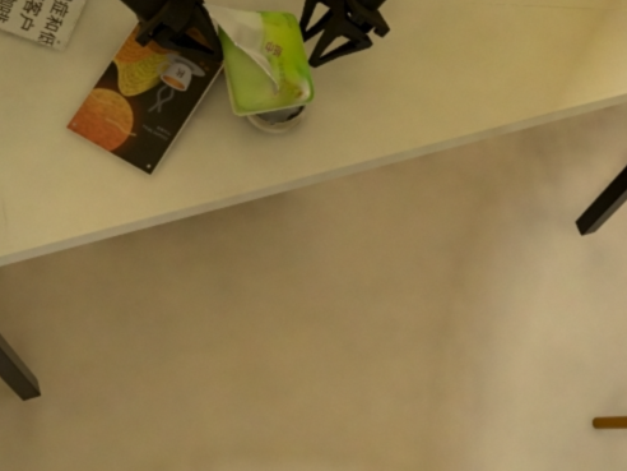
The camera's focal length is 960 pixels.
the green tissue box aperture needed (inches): 4.0
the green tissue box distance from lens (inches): 45.0
